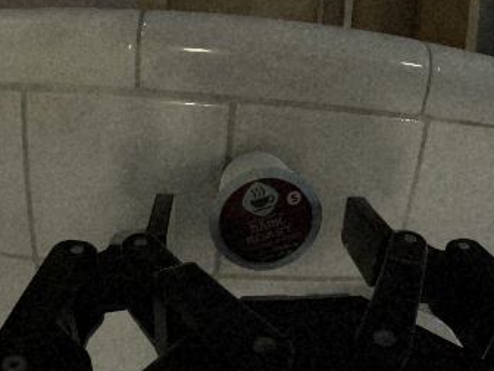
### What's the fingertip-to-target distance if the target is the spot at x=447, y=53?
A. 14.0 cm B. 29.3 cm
A

